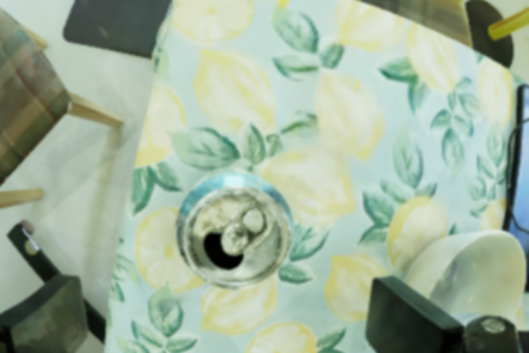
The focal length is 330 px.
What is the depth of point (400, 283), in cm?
7.6
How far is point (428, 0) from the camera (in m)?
0.553
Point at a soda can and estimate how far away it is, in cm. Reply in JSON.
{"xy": [242, 236], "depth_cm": 16.3}
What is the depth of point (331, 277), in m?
0.281
